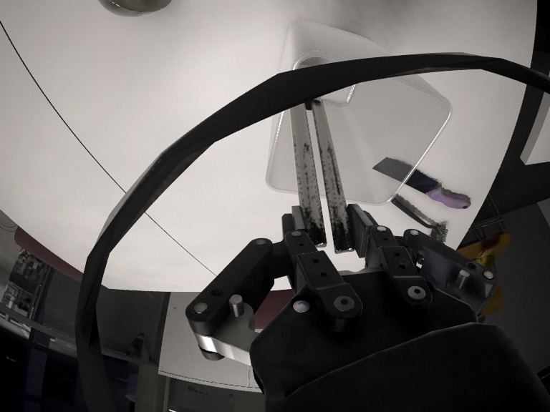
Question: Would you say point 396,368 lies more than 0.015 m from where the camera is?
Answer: yes

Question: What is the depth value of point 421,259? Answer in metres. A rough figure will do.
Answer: 0.58 m

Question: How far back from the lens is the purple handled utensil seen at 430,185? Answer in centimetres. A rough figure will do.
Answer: 39 cm

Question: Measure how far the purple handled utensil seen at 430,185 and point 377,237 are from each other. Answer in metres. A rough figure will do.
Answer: 0.36 m

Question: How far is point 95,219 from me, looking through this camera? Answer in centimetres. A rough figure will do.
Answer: 51 cm

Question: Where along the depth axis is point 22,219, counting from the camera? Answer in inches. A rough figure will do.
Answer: 22 in

